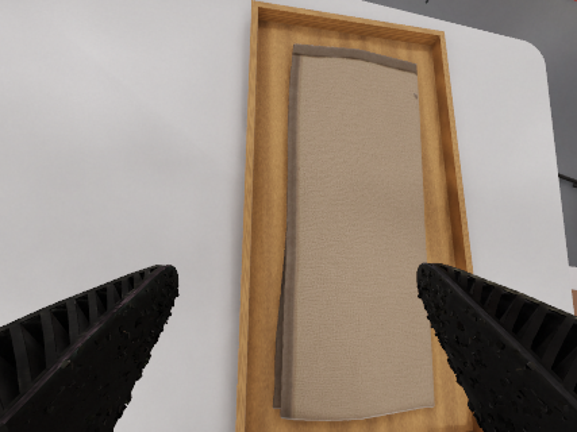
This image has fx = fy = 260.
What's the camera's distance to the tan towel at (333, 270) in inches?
10.5 inches
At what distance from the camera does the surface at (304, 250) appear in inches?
10.6 inches
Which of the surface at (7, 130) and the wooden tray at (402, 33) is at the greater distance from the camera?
the wooden tray at (402, 33)
